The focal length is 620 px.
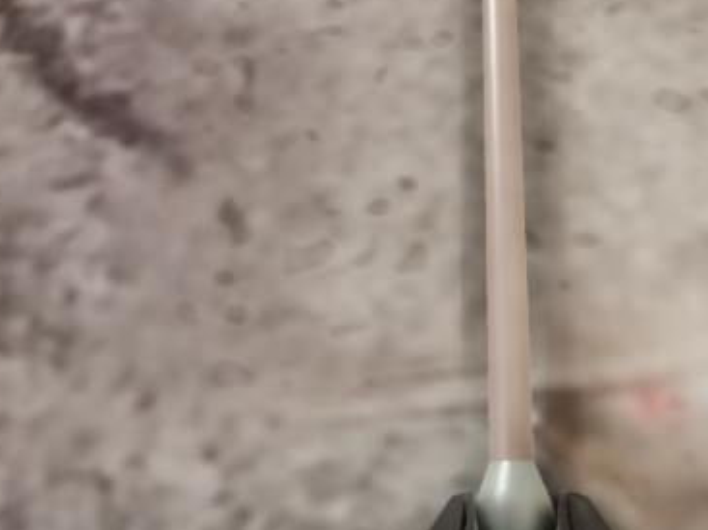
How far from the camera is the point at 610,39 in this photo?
4.93 inches

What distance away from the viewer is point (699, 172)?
0.360 feet

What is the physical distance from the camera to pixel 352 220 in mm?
128

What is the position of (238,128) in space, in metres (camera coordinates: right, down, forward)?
(-0.023, -0.030, 0.144)

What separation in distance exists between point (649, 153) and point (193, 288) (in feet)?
0.310

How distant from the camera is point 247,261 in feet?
0.433

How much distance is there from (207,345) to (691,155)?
101 millimetres

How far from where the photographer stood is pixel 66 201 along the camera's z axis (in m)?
0.150

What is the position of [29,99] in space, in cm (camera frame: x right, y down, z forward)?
(-7.1, -3.8, 16.3)

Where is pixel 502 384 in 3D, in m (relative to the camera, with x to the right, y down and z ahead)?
(0.024, 0.019, 0.097)

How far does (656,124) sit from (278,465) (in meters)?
0.097

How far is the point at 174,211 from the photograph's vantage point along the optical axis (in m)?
0.141

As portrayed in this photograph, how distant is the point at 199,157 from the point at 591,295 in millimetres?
88

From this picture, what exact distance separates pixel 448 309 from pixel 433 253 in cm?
1.2

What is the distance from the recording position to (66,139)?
15.6 cm

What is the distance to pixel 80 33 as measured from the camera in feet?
0.546

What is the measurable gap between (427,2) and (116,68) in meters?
0.073

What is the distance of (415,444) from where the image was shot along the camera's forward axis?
10.9cm
